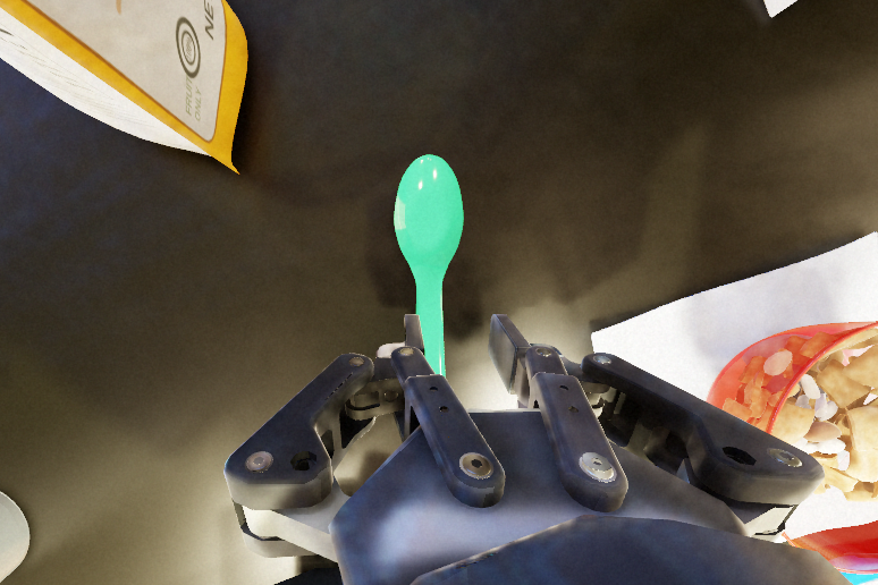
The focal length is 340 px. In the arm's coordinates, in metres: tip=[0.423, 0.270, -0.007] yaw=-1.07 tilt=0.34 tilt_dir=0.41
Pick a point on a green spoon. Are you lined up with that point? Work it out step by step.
Green spoon: at (433, 247)
Where the gripper would land: (449, 329)
Error right in the image: about -0.009 m
Error up in the image: about 0.042 m
Image right, in the arm's axes = (cos(yaw), sin(yaw)) = (cos(-1.07), sin(-1.07)) = (0.480, -0.877)
Image up, in the arm's axes = (-sin(yaw), cos(yaw)) = (0.877, 0.480)
Move = error right * image right + error up * image up = -0.009 * (0.480, -0.877) + 0.042 * (0.877, 0.480) = (0.033, 0.028) m
Target = tip + move = (0.423, 0.270) + (0.033, 0.028) = (0.456, 0.298) m
Length of the move = sqrt(0.033^2 + 0.028^2) = 0.043 m
Lined up (within 0.02 m)? 0.043 >= 0.02, so no
